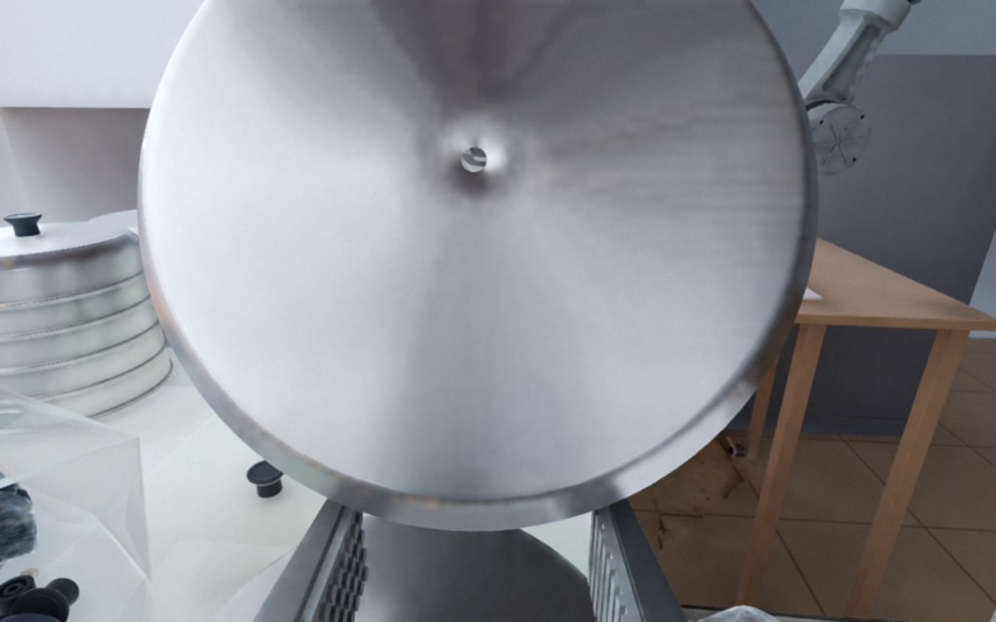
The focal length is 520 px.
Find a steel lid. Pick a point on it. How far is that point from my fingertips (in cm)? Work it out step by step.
Where the fingertips would meet: at (478, 534), depth ≈ 12.2 cm
Steel lid: at (515, 303), depth ≈ 10.2 cm
Forward = object depth - fingertip depth = 10.2 - 12.2 = -2.0 cm
Right of the fingertips ≈ 0.8 cm
Down from the fingertips ≈ -5.4 cm
Distance = √(forward² + right² + down²) = √((-2.0)² + 0.8² + (-5.4)²) = 5.8 cm
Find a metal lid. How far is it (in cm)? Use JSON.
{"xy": [129, 332], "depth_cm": 44.7}
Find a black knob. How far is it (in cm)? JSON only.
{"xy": [268, 474], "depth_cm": 34.6}
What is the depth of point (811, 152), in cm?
11.0
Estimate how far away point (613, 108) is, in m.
0.11
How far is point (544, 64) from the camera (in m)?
0.11
